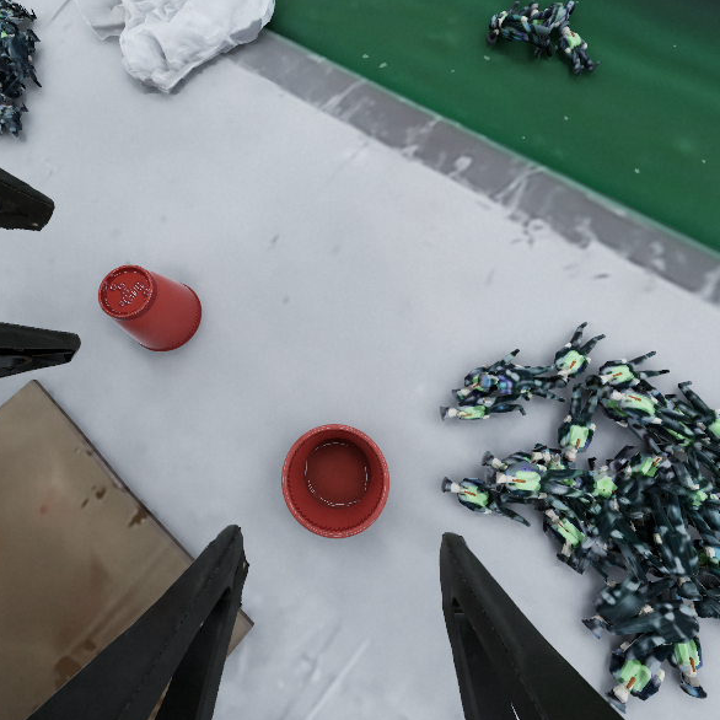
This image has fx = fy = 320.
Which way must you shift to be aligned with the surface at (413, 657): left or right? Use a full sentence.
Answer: The lateral correction needed for the surface at (413, 657) is to the right.
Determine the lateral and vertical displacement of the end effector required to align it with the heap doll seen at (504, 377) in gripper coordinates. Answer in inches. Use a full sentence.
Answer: The in-plane displacement from the gripper axis to the heap doll seen at (504, 377) amounts to 2.5 inches right and 1.1 inches up.
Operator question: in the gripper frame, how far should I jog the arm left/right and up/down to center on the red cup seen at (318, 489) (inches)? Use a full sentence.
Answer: The sideways and vertical offset from the gripper's axis to the red cup seen at (318, 489) is 0.4 inches left and 0.6 inches down.
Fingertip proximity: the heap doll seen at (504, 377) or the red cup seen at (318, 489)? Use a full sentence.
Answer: Between the red cup seen at (318, 489) and the heap doll seen at (504, 377), the end-of-arm tool is nearest to the red cup.
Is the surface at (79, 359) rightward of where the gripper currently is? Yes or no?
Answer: no
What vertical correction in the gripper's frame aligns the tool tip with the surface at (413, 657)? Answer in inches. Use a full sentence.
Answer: The gripper's vertical error to the surface at (413, 657), expressed in its own frame, is 2.9 inches down.
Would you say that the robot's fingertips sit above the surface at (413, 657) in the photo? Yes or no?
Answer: Yes.
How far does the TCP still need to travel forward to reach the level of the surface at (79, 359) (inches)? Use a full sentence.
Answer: Depth-wise, along the approach, the surface at (79, 359) lies in front of the fingers by 3.2 inches.
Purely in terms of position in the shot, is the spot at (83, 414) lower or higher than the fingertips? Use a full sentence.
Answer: The spot at (83, 414) is higher in the shot.
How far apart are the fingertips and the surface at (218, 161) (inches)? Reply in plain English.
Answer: Straight-line range from the fingertips to the surface at (218, 161): 8.1 inches.
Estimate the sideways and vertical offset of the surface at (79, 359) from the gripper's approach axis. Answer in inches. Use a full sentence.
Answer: The in-plane displacement from the gripper axis to the surface at (79, 359) amounts to 5.4 inches left and 0.7 inches up.
